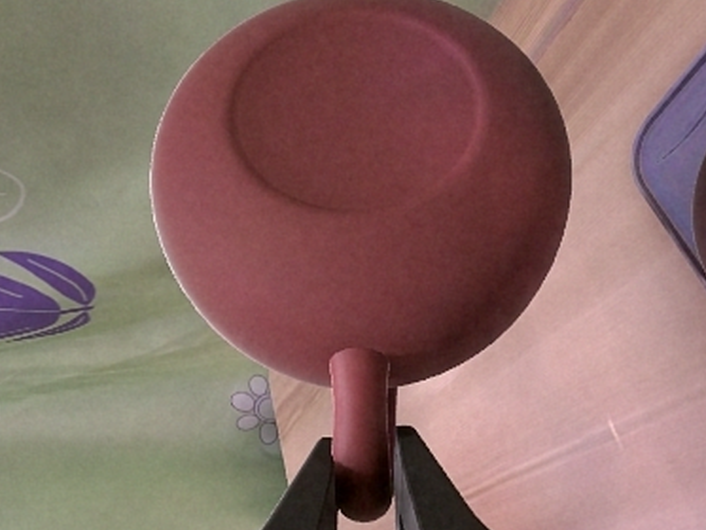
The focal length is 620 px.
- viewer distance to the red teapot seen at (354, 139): 10.4 centimetres
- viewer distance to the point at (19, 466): 67.3 centimetres
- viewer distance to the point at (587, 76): 29.8 centimetres
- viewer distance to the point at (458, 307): 9.8 centimetres
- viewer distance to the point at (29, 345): 56.9 centimetres
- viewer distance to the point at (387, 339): 9.8 centimetres
